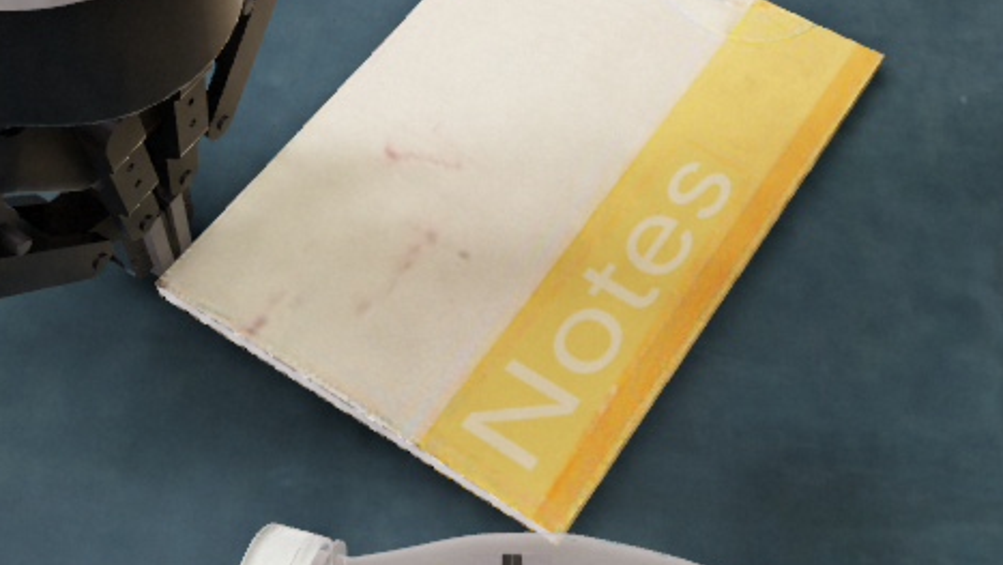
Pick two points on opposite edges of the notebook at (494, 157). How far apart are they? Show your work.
Real span ≈ 14.6 cm
Edge pixels: (360, 66), (717, 307)
Apparent span = √((717 - 360)² + (307 - 66)²) = 431 px
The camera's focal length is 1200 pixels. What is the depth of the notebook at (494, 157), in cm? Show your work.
Depth = focal length · real span / apparent span = 1200 · 14.6 / 431 = 40.6 cm
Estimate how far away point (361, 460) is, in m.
0.345
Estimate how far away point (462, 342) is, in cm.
35.4
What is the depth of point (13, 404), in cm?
35.3
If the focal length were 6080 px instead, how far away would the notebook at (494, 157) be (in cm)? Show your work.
Depth = focal length · real span / apparent span = 6080 · 14.6 / 431 = 206.0 cm
